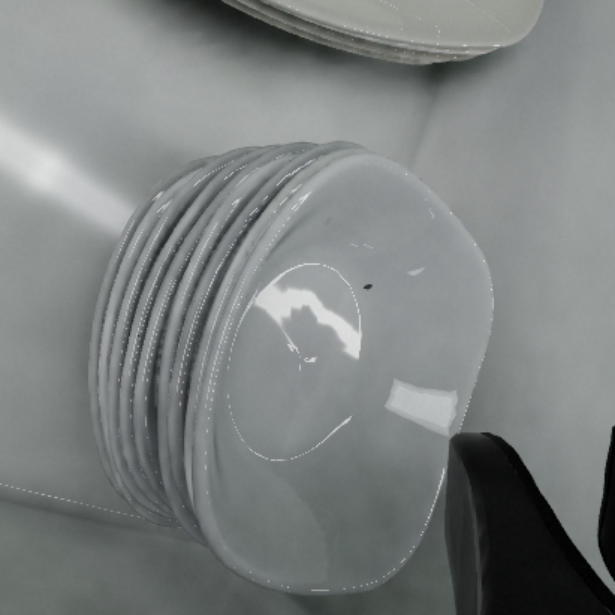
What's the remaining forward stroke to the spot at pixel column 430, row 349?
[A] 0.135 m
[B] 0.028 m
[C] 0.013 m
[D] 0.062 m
A
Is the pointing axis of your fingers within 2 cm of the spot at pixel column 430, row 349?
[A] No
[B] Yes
A
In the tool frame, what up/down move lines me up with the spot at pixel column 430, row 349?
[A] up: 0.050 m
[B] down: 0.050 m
B
